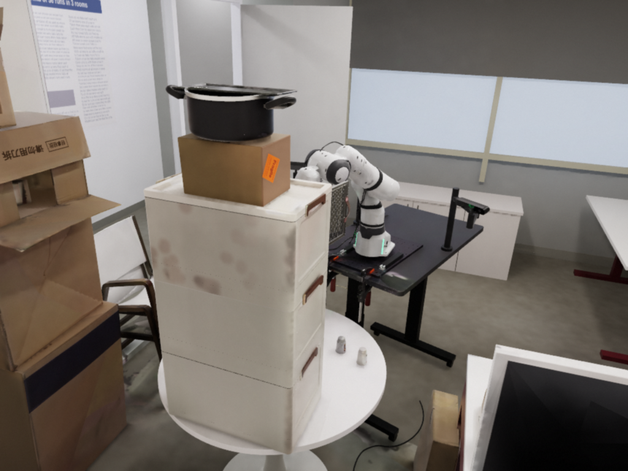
how far apart the carton at (432,438) and the surface at (240,208) -> 134 cm
How far off is the carton at (432,438) from whoever took this picture? -> 195 cm
Tell me how far it is between the surface at (174,244) and the surface at (378,238). -> 113 cm
